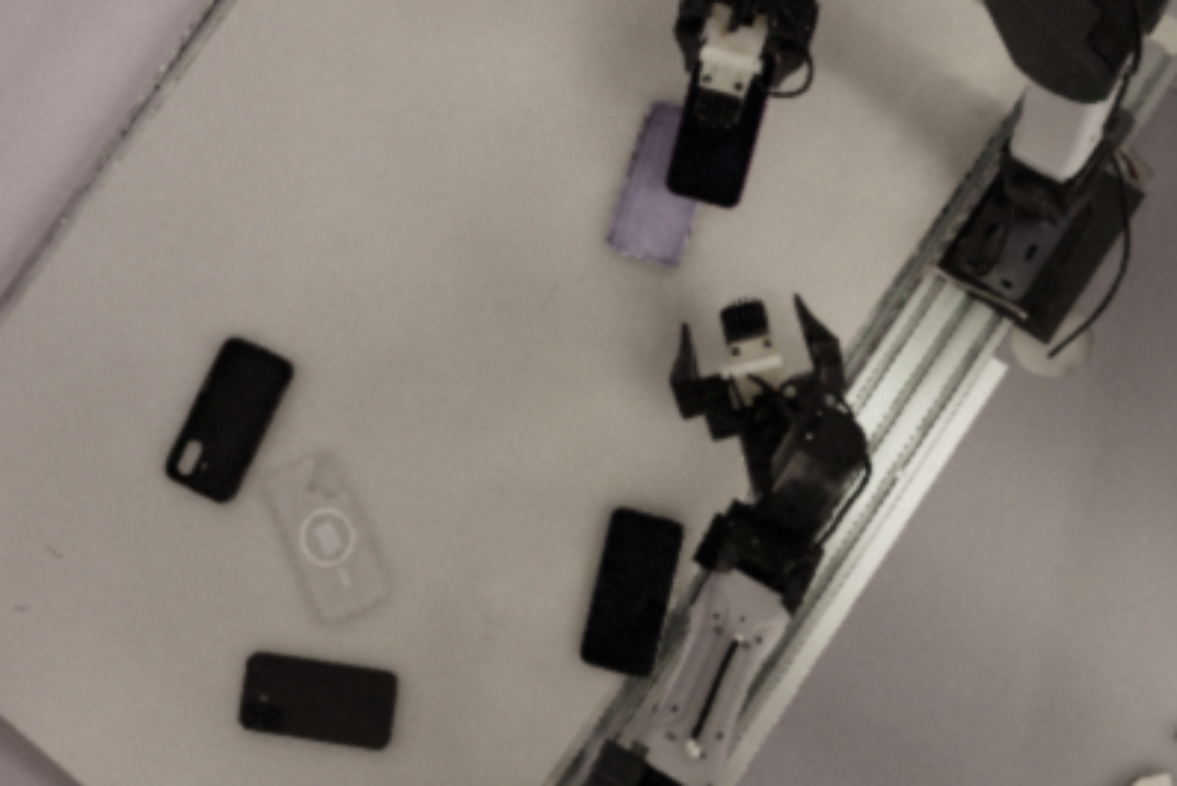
Query: is the black phone case at (232, 413) thinner than 2 in across
Result: No
Query: How wide does the black phone at (369, 704) measure? Tell me briefly.
Result: 2.9 in or so.
Query: Quick question, how long is the black phone at (369, 704)? Tell me briefly.
Result: I'd put the black phone at (369, 704) at 5.8 in.
Query: Determine the length of the clear phone case at (312, 517). Tell me briefly.
Result: Around 6.0 in long.
Query: What size is the black phone case at (232, 413) along its longest edge? Tell me briefly.
Result: I'd put the black phone case at (232, 413) at 6.1 in.
